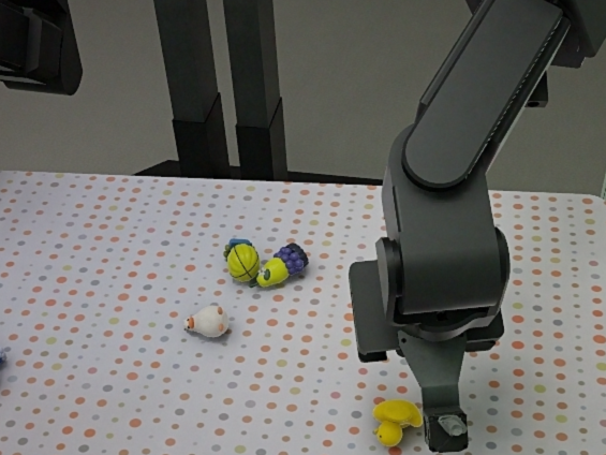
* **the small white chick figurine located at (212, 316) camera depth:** 0.81 metres
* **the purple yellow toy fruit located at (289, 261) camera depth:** 0.87 metres
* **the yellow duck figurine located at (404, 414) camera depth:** 0.73 metres
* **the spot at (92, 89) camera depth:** 2.49 metres
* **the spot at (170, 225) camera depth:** 0.95 metres
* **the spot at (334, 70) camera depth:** 2.51 metres
